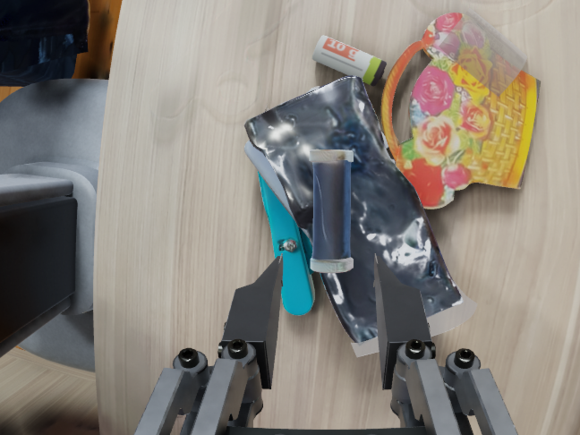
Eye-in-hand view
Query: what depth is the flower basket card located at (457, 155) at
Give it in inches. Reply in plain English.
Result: Depth: 9.7 in.
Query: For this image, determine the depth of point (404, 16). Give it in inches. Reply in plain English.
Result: About 9.9 in.
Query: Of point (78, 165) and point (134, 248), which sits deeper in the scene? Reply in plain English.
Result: Point (78, 165) is further away.
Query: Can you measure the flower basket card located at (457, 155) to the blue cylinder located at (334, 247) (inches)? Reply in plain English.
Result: Approximately 3.6 in.
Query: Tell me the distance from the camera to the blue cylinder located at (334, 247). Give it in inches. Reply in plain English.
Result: About 8.4 in from the camera.
